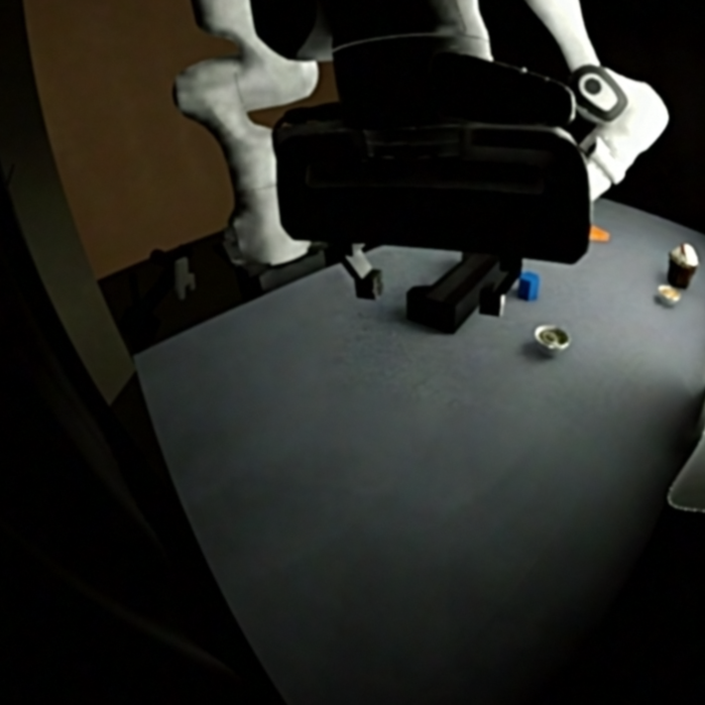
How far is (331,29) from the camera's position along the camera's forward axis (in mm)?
166

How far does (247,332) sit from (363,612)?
396 millimetres

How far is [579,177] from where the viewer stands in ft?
0.524

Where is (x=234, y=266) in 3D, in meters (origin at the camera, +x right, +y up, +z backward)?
(-0.221, 0.161, -0.706)

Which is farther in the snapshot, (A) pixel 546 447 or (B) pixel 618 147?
(B) pixel 618 147

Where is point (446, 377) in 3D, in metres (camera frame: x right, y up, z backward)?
(0.103, -0.028, -0.426)

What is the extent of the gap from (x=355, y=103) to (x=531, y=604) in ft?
1.095

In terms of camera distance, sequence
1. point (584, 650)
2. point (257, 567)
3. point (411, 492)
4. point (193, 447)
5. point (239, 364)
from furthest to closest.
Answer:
1. point (239, 364)
2. point (193, 447)
3. point (411, 492)
4. point (257, 567)
5. point (584, 650)

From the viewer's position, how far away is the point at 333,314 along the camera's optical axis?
0.550 metres

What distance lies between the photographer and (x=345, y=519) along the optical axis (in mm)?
303

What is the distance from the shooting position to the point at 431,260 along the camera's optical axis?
659mm

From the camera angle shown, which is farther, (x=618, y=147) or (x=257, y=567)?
(x=618, y=147)

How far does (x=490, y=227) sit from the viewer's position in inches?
7.94

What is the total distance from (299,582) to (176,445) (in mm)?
200

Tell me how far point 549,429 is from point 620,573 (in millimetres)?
158

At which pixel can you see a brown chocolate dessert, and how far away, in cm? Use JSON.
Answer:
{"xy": [684, 258], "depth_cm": 48.3}

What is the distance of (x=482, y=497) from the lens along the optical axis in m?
0.304

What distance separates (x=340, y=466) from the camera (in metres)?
0.347
